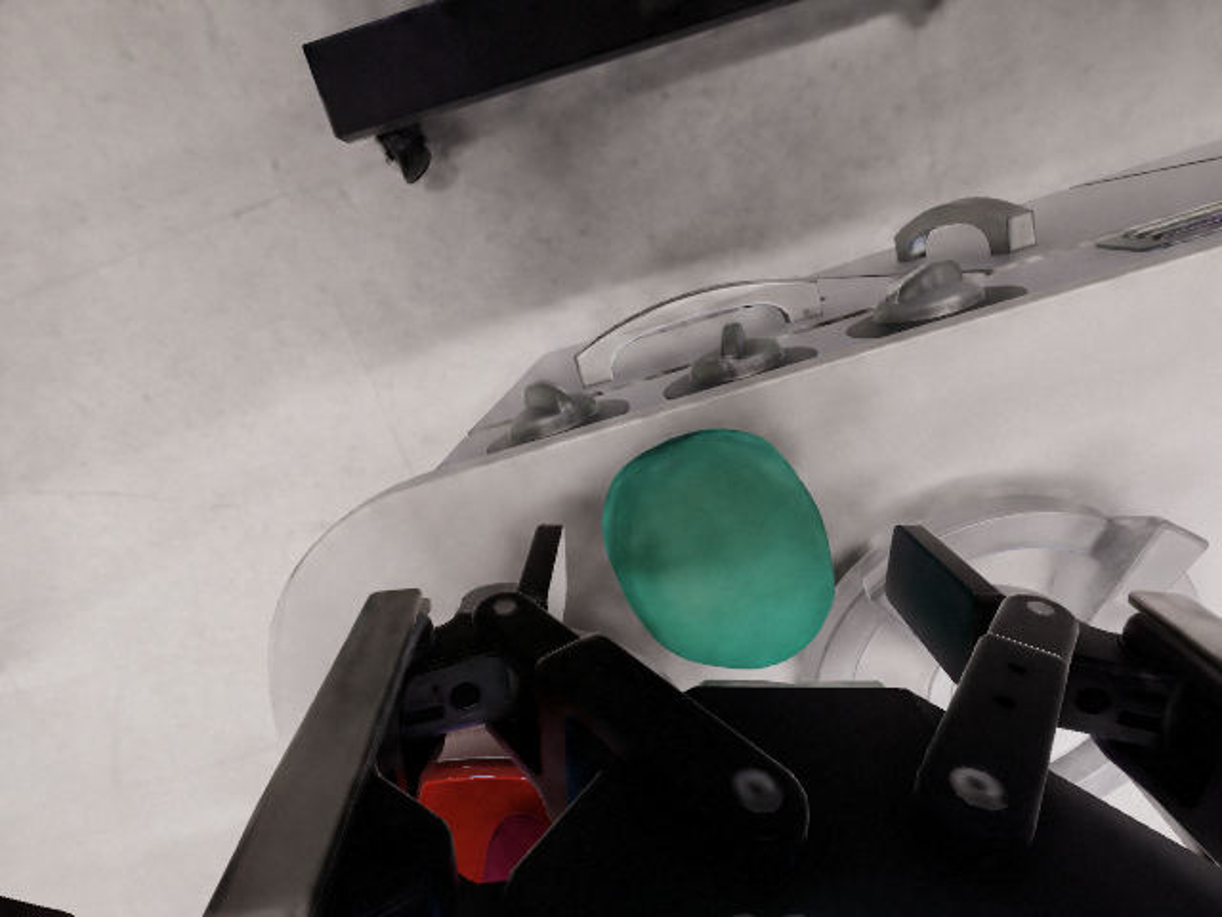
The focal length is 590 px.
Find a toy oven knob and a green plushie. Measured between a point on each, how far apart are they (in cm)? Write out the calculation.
Toy oven knob: at (913, 298), depth ≈ 21.4 cm
Green plushie: at (736, 585), depth ≈ 13.9 cm
Offset in the image plane ≈ 12.0 cm
Depth offset = 21.4 - 13.9 = 7.5 cm
Distance = √(offset in the image plane² + depth offset²) = √(12.0² + 7.5²) = 14.2 cm
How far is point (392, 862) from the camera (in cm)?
6.8
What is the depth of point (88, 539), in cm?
68.6
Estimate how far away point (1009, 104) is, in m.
0.535
